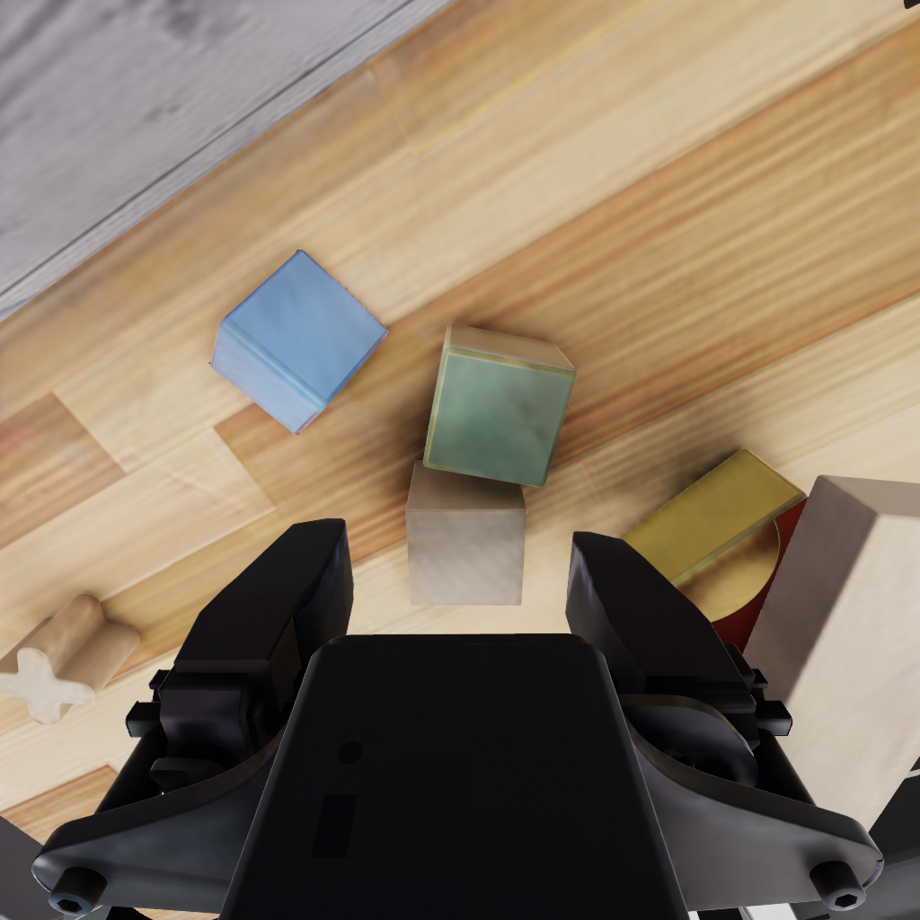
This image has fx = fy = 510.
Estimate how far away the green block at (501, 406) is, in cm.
11.2
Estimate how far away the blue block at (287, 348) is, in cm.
13.7
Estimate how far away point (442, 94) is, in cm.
11.5
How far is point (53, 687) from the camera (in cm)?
15.4
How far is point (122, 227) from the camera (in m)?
0.123
